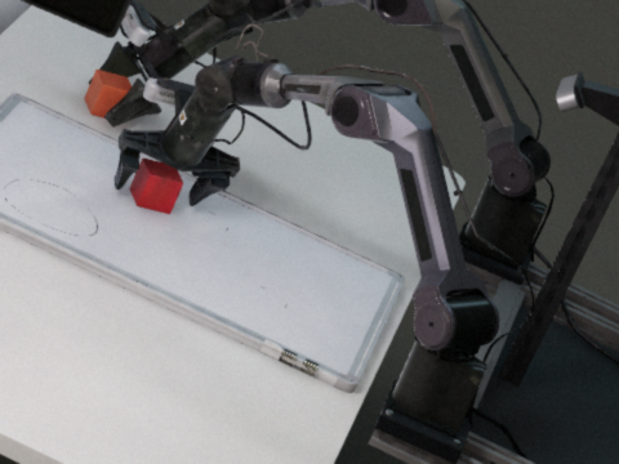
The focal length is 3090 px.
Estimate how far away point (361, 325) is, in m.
4.054
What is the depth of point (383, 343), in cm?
406.9
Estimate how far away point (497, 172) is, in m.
4.237
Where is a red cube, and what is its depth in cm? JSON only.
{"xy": [155, 177], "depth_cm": 406.1}
